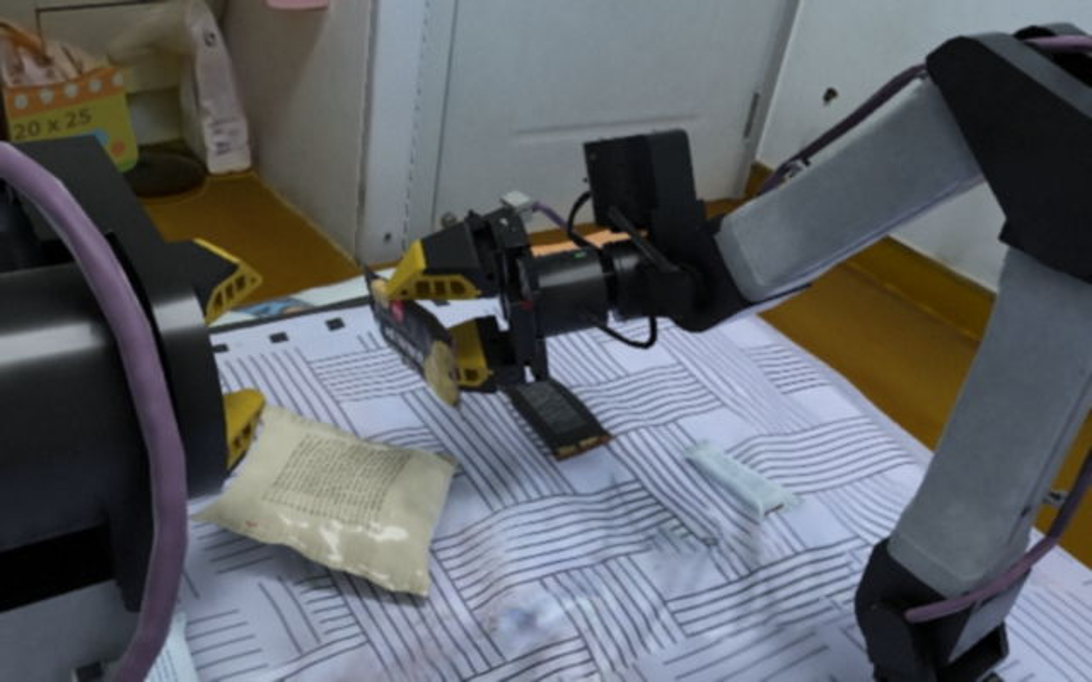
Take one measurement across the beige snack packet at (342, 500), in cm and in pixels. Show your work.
Real size ≈ 14.9 cm
Edge pixels: (238, 470), (434, 527)
Size in pixels = sqrt((434 - 238)^2 + (527 - 470)^2) = 204 px
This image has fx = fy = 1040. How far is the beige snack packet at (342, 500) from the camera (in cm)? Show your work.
Distance = focal length * real size / size in pixels = 1040 * 14.9 / 204 = 76.0 cm
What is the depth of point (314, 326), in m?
0.986
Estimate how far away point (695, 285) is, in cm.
63.6
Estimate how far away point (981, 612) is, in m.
0.565
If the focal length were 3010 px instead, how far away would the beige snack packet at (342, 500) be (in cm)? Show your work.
Distance = focal length * real size / size in pixels = 3010 * 14.9 / 204 = 219.8 cm
